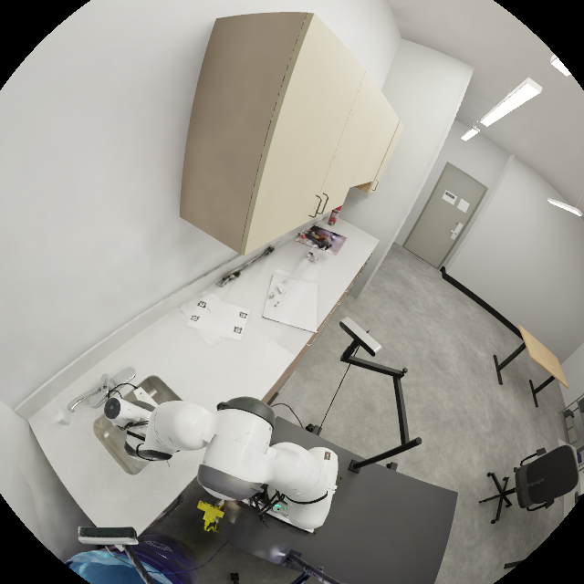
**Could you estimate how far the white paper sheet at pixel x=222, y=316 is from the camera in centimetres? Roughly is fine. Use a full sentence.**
The estimated depth of the white paper sheet at pixel x=222, y=316 from the camera is 120 cm.

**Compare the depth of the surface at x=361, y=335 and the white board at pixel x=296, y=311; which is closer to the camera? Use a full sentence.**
When the surface at x=361, y=335 and the white board at pixel x=296, y=311 are compared by distance to the camera, the closer is the surface at x=361, y=335.

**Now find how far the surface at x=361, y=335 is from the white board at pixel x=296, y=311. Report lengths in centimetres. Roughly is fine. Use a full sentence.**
The white board at pixel x=296, y=311 and the surface at x=361, y=335 sit about 63 cm from each other.

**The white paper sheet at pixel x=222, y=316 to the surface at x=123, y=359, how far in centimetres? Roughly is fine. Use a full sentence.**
Going straight from the white paper sheet at pixel x=222, y=316 to the surface at x=123, y=359 covers 54 cm.

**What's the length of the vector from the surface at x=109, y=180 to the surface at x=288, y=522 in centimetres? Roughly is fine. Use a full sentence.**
The Euclidean distance from the surface at x=109, y=180 to the surface at x=288, y=522 measures 132 cm.

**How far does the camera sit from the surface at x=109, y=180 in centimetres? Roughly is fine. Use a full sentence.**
From the lens, the surface at x=109, y=180 is about 52 cm away.

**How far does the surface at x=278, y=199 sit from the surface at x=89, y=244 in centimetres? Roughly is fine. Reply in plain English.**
Straight-line distance, the surface at x=89, y=244 to the surface at x=278, y=199: 63 cm.

